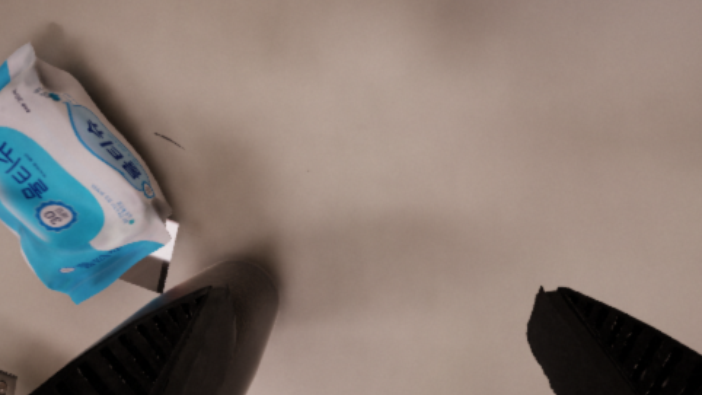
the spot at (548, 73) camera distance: 21 cm
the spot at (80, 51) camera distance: 24 cm
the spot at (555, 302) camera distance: 11 cm
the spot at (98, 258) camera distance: 24 cm
